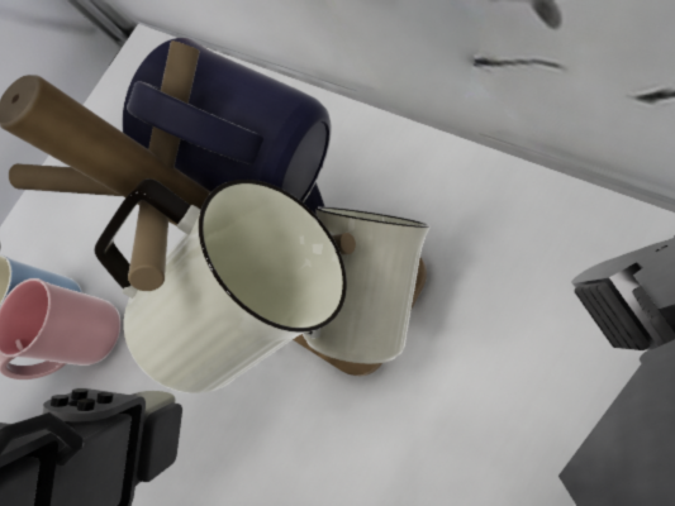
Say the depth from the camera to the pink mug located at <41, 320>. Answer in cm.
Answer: about 54.1 cm
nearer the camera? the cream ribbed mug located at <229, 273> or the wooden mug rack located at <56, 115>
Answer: the wooden mug rack
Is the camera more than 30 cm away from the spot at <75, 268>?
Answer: yes
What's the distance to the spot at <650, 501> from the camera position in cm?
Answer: about 4.3 cm
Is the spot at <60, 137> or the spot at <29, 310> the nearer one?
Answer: the spot at <60, 137>
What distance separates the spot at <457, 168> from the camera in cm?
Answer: about 44.2 cm
